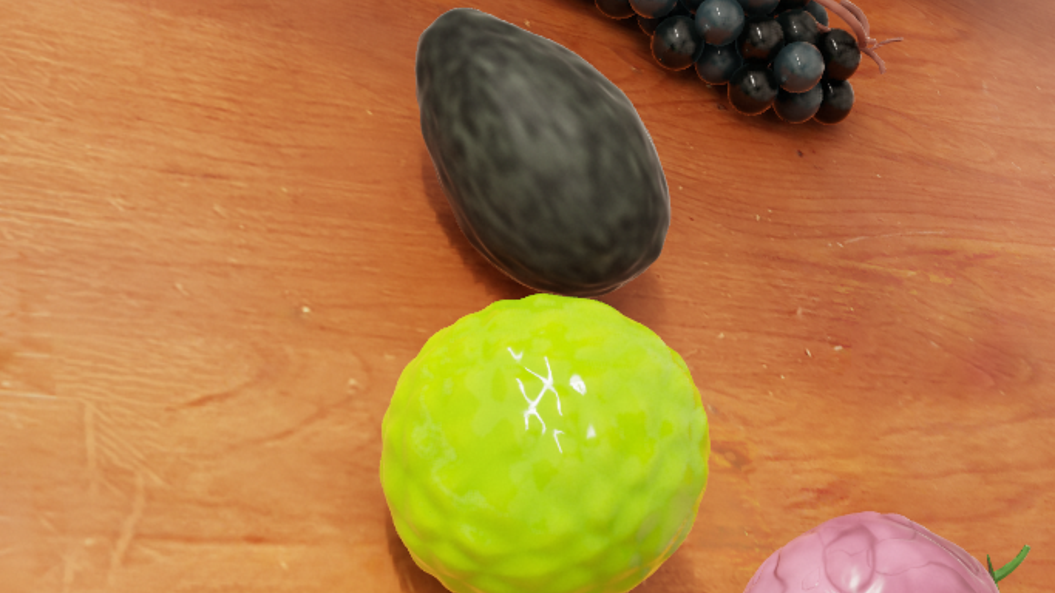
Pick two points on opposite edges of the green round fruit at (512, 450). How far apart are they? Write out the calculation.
Real span ≈ 6.9 cm
Edges: (381, 434), (707, 474)
Span in the image = √((707 - 381)² + (474 - 434)²) = 328 px
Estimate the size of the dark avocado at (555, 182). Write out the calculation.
Real span ≈ 8.7 cm
Edges: (468, 7), (610, 291)
Span in the image = √((610 - 468)² + (291 - 7)²) = 318 px
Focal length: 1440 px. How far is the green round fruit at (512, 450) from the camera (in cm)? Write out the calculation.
Distance from the camera = focal length × real span / span in the image = 1440 × 6.9 / 328 = 30.3 cm
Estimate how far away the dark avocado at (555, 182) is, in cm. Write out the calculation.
Distance from the camera = focal length × real span / span in the image = 1440 × 8.7 / 318 = 39.4 cm
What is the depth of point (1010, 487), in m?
0.458
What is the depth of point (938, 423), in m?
0.464
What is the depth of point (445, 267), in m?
0.404
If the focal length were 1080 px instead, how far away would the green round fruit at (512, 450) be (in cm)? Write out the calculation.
Distance from the camera = focal length × real span / span in the image = 1080 × 6.9 / 328 = 22.7 cm
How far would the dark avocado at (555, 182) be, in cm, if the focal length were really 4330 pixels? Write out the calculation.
Distance from the camera = focal length × real span / span in the image = 4330 × 8.7 / 318 = 118.5 cm
